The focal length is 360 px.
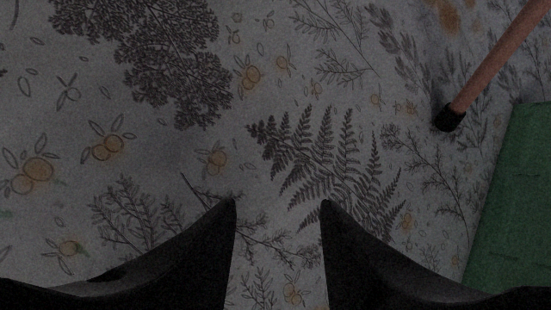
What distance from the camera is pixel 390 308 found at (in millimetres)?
71

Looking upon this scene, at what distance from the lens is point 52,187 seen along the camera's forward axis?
0.183 metres

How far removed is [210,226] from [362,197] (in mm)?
196

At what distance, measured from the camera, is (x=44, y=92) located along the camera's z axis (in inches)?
7.15

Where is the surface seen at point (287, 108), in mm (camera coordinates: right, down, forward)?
(9, -32, 251)

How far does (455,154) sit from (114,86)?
0.977 ft

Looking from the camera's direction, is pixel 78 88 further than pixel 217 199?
No

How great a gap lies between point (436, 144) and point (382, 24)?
11.9 centimetres

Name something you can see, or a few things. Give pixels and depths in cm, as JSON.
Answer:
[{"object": "pink music stand", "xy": [473, 84], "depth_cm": 27.6}]

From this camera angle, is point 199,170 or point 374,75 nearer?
point 199,170

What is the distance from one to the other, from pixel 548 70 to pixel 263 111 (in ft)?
1.257

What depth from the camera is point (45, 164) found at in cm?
18.2

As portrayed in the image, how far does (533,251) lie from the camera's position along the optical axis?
30.8cm

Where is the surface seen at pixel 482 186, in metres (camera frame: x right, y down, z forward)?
(0.209, 0.032, 0.362)

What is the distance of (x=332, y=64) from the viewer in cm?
26.9

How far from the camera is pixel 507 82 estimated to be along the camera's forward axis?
0.382 m

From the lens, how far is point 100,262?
19.4 cm

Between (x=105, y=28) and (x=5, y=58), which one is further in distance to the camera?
(x=105, y=28)
